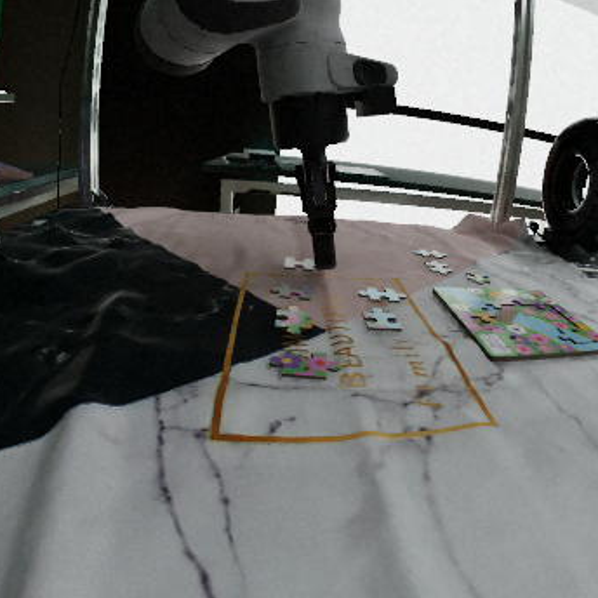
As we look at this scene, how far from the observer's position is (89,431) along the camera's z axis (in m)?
0.187

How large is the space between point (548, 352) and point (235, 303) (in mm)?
281

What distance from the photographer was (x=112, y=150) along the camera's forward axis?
6.112ft

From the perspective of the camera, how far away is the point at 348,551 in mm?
151

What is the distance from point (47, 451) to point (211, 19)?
11.92 inches

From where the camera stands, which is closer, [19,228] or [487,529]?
[487,529]

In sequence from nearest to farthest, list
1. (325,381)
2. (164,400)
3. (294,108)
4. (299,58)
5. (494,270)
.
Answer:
(164,400) < (325,381) < (299,58) < (294,108) < (494,270)

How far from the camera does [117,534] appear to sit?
0.468ft

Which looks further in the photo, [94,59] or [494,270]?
[94,59]

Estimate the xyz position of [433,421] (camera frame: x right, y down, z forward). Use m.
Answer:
(0.081, 0.077, 0.235)

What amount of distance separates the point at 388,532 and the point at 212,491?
0.082 metres

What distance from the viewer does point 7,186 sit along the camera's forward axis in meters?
0.828

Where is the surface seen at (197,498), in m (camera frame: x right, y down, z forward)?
(-0.048, 0.094, 0.172)

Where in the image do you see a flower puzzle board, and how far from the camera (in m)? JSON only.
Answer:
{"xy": [544, 336], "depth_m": 0.333}

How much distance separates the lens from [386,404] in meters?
0.249

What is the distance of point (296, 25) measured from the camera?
293 mm

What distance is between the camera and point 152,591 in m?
0.123

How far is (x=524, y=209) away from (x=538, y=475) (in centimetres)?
151.5
